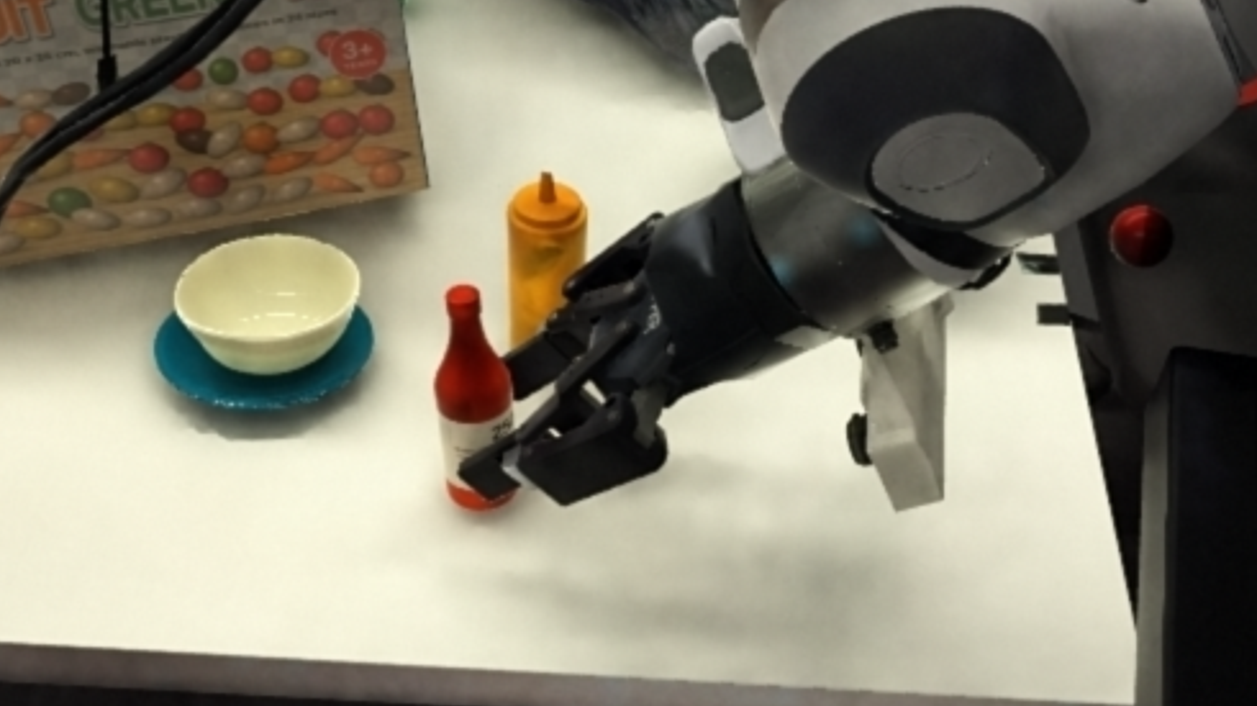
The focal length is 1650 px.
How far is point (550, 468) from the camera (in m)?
0.64
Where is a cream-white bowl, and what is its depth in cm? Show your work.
Position in the image: (278, 281)
Endpoints: (174, 305), (353, 305)
Apparent size = 353 - 174 = 179 px
Real size ≈ 8.0 cm
Distance from the camera = focal length · real size / apparent size = 1650 · 8.0 / 179 = 73.7 cm
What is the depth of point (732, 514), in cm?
74.7
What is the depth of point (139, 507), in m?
0.71
